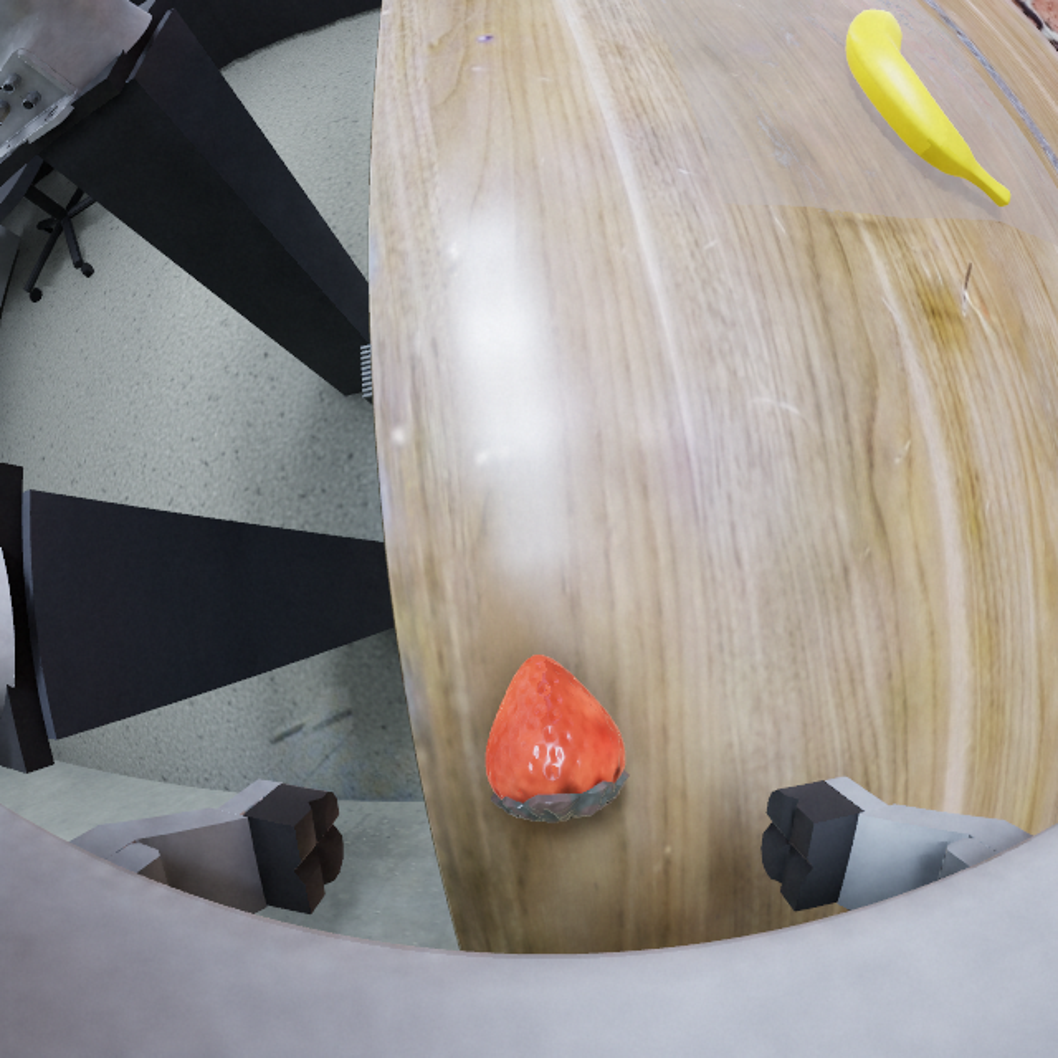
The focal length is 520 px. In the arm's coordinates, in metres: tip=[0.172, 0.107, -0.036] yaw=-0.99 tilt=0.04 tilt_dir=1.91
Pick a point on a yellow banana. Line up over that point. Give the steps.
Yellow banana: at (872, 73)
Going straight down, the gripper lands at: (558, 745)
Offset right in the image ≈ 0.170 m
Offset up in the image ≈ 0.295 m
Image right, in the arm's axes = (cos(yaw), sin(yaw)) = (cos(-0.99), sin(-0.99)) = (0.549, -0.836)
Image up, in the arm's axes = (-sin(yaw), cos(yaw)) = (0.836, 0.549)
Move = offset right × image right + offset up × image up = 0.170 × (0.549, -0.836) + 0.295 × (0.836, 0.549) = (0.340, 0.020) m
New position = tip + move = (0.172, 0.107) + (0.340, 0.020) = (0.512, 0.127) m
Length of the move = √(0.340² + 0.020²) = 0.341 m
Lined up before the move (within 0.02 m)? 0.341 ≥ 0.02, so no
